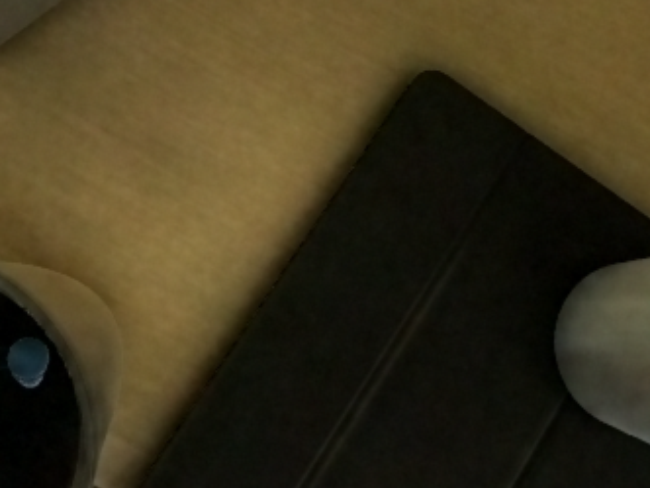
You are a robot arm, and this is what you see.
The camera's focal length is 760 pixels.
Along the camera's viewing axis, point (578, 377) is 33.4cm out.
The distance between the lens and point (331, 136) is 35.2cm.
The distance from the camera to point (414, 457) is 33.9cm.
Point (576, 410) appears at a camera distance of 35.6cm.
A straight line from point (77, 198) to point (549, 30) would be 23.9cm long.
